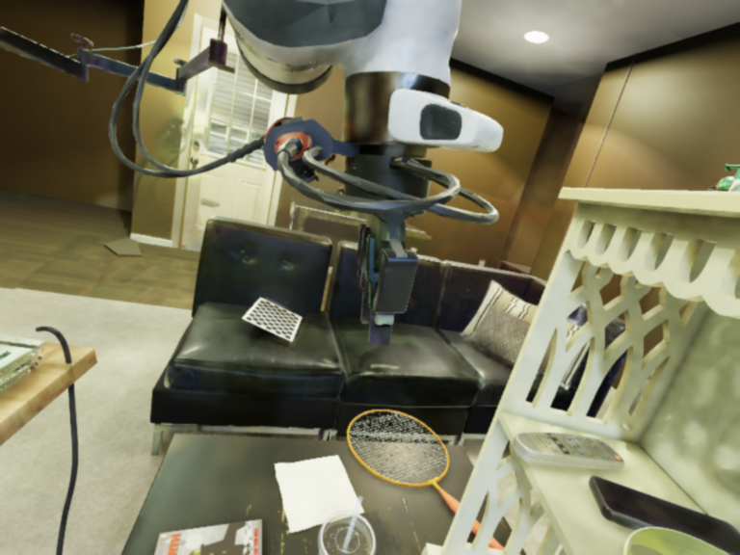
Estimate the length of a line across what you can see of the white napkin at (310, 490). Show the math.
Real span ~ 16.3 cm
Endpoints: (282, 498), (349, 481)
Span in the image = sqrt((349 - 282)**2 + (498 - 481)**2) = 69 px
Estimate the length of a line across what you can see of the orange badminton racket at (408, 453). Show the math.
Real span ~ 29.6 cm
Endpoints: (348, 424), (446, 471)
Span in the image = sqrt((446 - 348)**2 + (471 - 424)**2) = 109 px
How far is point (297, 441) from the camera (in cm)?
91.6
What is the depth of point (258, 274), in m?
1.653
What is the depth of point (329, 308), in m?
1.816
